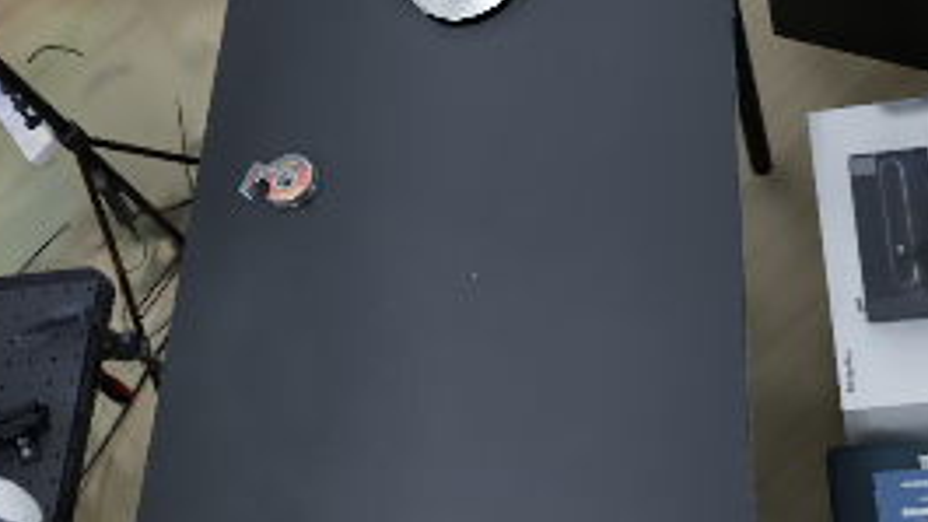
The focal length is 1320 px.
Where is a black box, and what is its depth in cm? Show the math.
Position in the image: (901, 187)
Edge pixels: (888, 150), (909, 318)
Apparent span = √((909 - 888)² + (318 - 150)²) = 169 px
Real span ≈ 21.2 cm
Depth = focal length × real span / apparent span = 1320 × 21.2 / 169 = 165.6 cm
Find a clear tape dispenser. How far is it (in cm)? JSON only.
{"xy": [281, 194], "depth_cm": 163.4}
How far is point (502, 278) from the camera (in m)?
1.536
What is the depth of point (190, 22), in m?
2.835
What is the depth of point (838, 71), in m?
2.460
